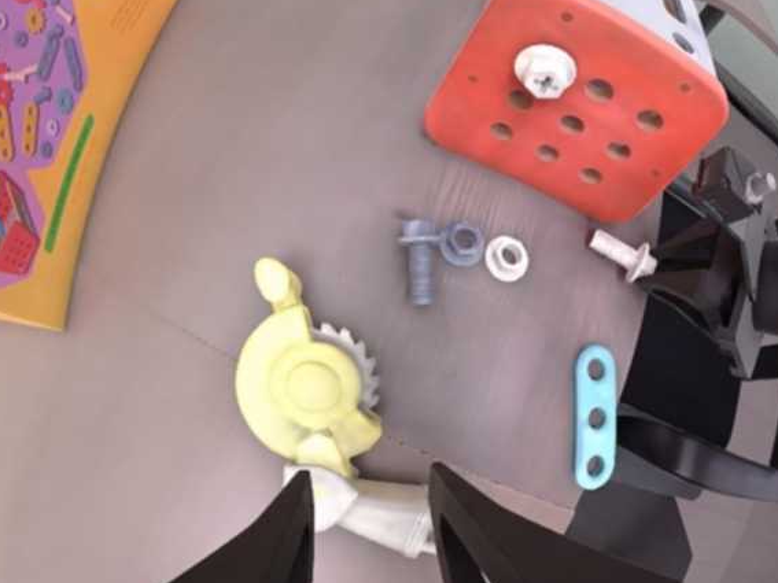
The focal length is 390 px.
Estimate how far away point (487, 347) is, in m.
0.249
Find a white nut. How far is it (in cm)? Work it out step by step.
Location: (519, 269)
Edges: (506, 235), (506, 281)
Size in the image = 281 - 235 = 46 px
Real size ≈ 3.1 cm
Depth = focal length × real size / size in the image = 390 × 3.1 / 46 = 26.3 cm
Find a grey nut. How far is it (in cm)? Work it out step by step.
Location: (468, 257)
Edges: (444, 227), (477, 260)
Size in the image = √((477 - 444)² + (260 - 227)²) = 47 px
Real size ≈ 3.2 cm
Depth = focal length × real size / size in the image = 390 × 3.2 / 47 = 26.6 cm
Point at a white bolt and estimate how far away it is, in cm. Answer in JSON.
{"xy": [553, 77], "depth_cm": 15.4}
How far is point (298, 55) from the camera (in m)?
0.301
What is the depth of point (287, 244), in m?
0.264
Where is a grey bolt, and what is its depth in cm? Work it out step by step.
Location: (421, 232)
Edges: (419, 219), (419, 304)
Size in the image = 304 - 219 = 85 px
Real size ≈ 5.2 cm
Depth = focal length × real size / size in the image = 390 × 5.2 / 85 = 23.9 cm
